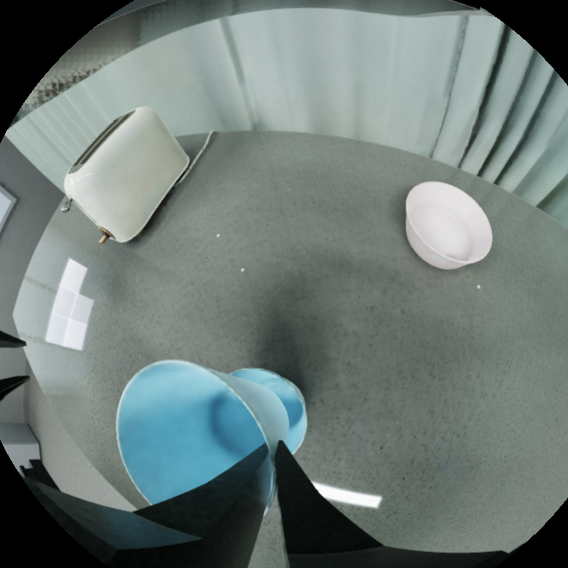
<question>The pink bowl at (442,219) — depth? Measure in centimetres.</question>
<answer>26.4 cm</answer>
<question>Which one is more in the foreground, the surface at (193,85) or the surface at (271,211)?</question>
<answer>The surface at (271,211)</answer>
<question>Where along the depth axis is the cream white toaster at (129,168), counting from the camera? Measure in centimetres.</question>
<answer>26.9 cm</answer>
<question>I'm trying to tell which is farther from the camera, the surface at (373,119) or the surface at (395,492).</question>
<answer>The surface at (373,119)</answer>
<question>What is the range offset of the surface at (48,337) behind the surface at (389,535)? Measure in centimetres.</question>
<answer>21.1 cm</answer>
<question>What distance separates the surface at (105,431) from the camera? Measure in centimetres.</question>
<answer>24.5 cm</answer>
